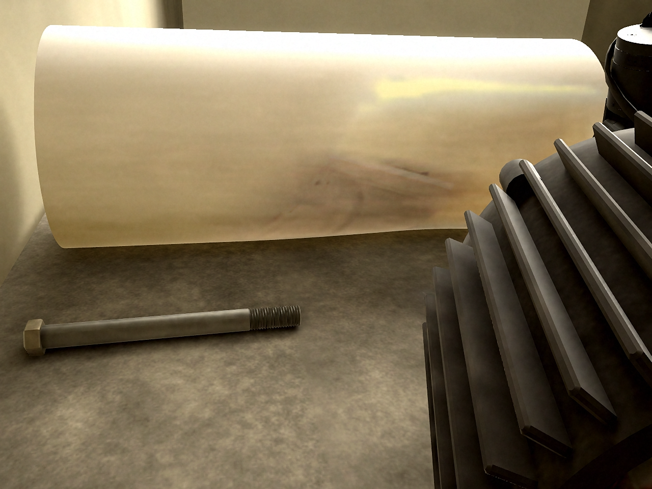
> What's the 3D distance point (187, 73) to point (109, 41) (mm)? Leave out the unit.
87
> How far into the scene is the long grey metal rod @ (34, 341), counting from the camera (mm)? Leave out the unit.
502
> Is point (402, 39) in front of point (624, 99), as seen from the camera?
No
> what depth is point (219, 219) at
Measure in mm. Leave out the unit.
632
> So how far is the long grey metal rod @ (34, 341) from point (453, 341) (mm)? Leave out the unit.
381
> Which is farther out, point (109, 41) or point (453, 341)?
point (109, 41)
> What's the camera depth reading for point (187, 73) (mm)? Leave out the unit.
587
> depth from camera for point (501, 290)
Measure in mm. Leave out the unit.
258
